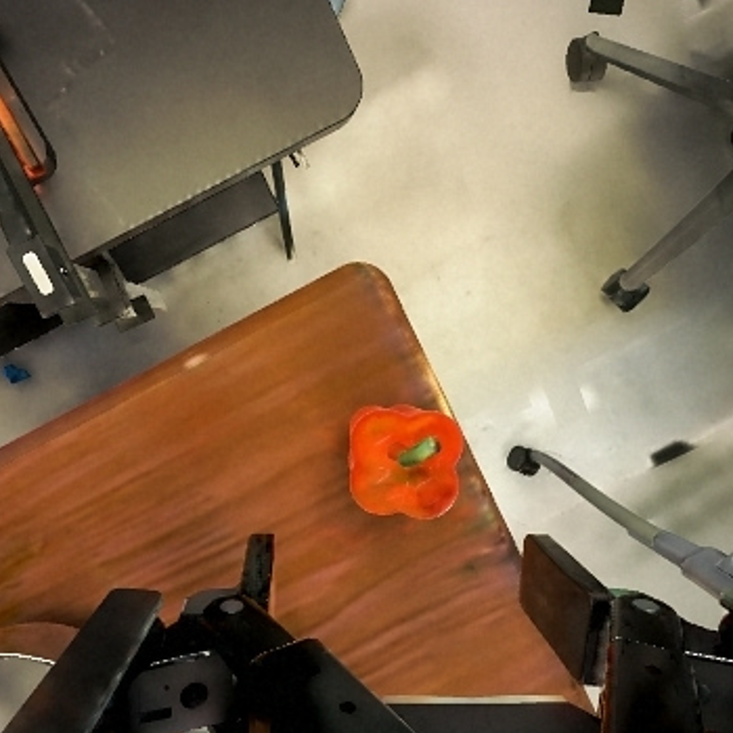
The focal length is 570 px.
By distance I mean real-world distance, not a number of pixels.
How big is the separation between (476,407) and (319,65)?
85.9 cm

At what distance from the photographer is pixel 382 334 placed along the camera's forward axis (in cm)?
27.2

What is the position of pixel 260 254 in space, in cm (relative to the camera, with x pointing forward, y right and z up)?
(99.7, -19.2, 18.8)

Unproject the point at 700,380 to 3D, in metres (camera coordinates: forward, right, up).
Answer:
(1.173, 0.630, -0.036)

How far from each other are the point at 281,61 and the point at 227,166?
5.7 centimetres

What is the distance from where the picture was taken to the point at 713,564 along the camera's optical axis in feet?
2.282

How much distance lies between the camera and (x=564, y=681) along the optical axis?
308mm

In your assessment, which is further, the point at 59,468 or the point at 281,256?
the point at 281,256

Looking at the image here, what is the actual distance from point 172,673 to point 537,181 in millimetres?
1097

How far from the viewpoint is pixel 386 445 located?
0.219 m

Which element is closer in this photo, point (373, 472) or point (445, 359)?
point (373, 472)

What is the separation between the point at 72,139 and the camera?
28.1 centimetres

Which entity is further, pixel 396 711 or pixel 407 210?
pixel 407 210

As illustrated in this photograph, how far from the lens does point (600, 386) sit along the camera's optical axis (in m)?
1.137

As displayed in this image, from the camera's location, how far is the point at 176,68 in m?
0.288

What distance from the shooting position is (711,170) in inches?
44.60

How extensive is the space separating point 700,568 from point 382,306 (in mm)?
630

